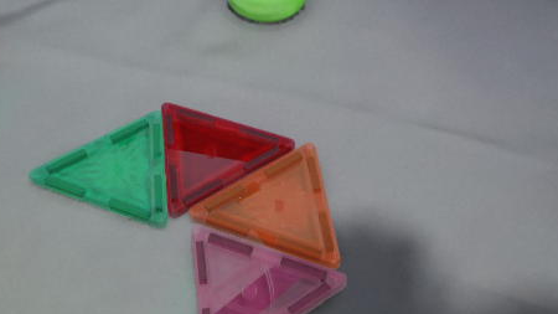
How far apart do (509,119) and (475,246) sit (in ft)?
0.282

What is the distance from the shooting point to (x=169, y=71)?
446 millimetres

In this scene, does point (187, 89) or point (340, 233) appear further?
point (187, 89)

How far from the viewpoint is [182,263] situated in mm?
361

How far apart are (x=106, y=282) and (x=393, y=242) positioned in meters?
0.127

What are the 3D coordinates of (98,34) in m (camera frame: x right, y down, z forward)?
(-0.102, -0.069, 0.467)

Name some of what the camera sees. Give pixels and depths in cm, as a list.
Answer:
- pink triangle tile (239, 297): 34.3 cm
- teal green triangle tile (128, 175): 38.8 cm
- red triangle tile (203, 142): 40.3 cm

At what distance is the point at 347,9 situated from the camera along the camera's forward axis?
1.591 ft

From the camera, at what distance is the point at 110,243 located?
14.47 inches

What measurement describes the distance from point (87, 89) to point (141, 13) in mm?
70

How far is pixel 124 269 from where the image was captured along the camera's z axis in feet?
1.175

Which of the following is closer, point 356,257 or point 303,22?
point 356,257

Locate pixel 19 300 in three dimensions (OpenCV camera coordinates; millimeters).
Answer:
(-109, 60, 347)

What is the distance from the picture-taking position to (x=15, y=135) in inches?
16.22

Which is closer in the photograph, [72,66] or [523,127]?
[523,127]

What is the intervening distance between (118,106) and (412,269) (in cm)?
17.3

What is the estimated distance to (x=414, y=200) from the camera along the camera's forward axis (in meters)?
0.386

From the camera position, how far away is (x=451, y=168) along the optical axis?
0.400 m
